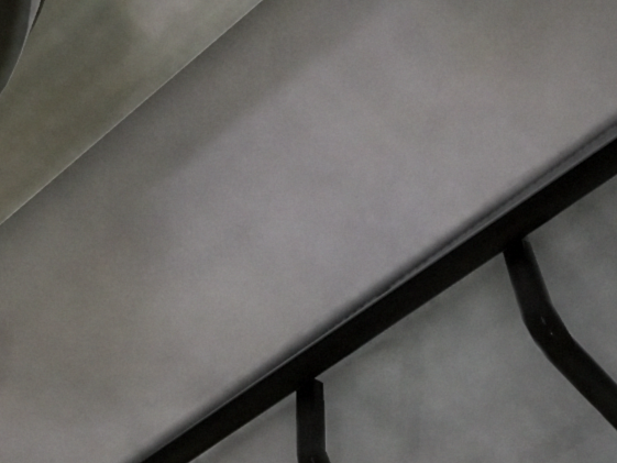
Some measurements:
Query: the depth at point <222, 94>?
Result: 26.5 cm.
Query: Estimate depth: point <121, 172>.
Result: 27.4 cm.
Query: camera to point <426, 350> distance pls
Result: 32.8 cm.
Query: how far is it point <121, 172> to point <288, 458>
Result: 10.6 cm.
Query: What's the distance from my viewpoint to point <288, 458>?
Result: 34.6 cm.
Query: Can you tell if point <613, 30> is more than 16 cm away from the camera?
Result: Yes.
